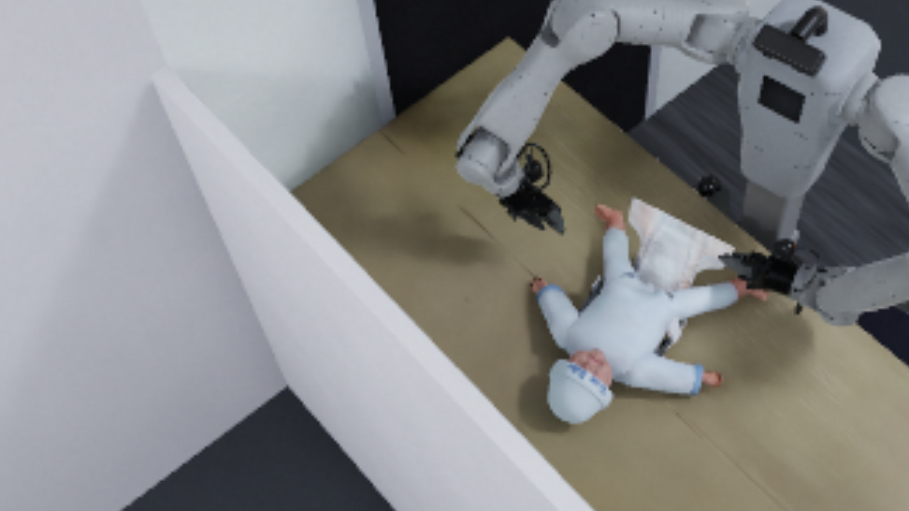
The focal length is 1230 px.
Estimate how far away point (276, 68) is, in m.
2.56
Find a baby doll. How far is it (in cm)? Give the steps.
Location: (601, 341)
Opposite edges: (530, 284), (720, 384)
Span in the image = √((720 − 530)² + (384 − 284)²) = 215 px
Real span ≈ 45.5 cm
Distance from the camera = focal length × real span / span in the image = 1230 × 45.5 / 215 = 260.3 cm
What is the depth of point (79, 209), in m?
2.48
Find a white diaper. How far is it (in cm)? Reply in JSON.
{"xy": [666, 248], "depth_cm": 257.8}
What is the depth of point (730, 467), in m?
2.44
